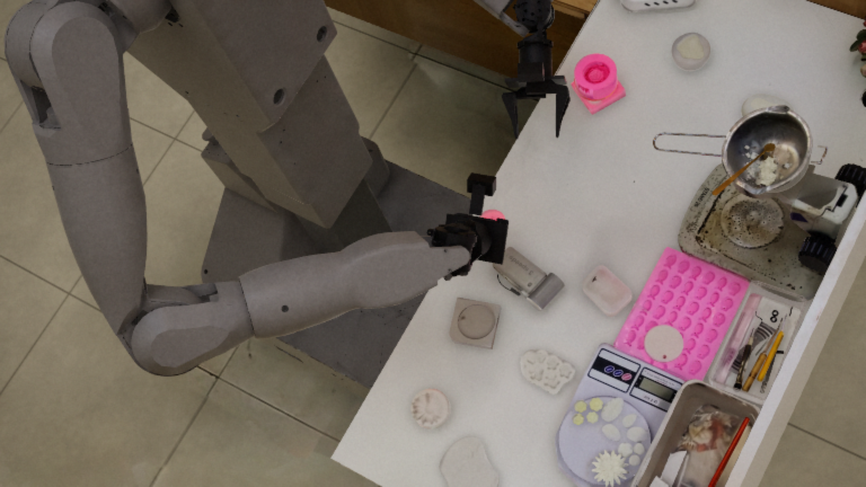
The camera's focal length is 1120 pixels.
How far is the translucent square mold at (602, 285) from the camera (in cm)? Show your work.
True size ≈ 8.2 cm
Opposite edges: (589, 273), (624, 307)
Size in the image = √((624 − 589)² + (307 − 273)²) = 49 px
Distance from the camera = focal length × true size / size in the image = 1120 × 8.2 / 49 = 187.4 cm
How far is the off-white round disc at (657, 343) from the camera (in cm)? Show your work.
True size ≈ 6.2 cm
Opposite edges: (644, 343), (683, 343)
Size in the image = 683 − 644 = 39 px
Distance from the camera = focal length × true size / size in the image = 1120 × 6.2 / 39 = 178.1 cm
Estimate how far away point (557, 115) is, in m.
1.925
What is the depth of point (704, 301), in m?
1.857
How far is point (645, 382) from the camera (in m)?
1.813
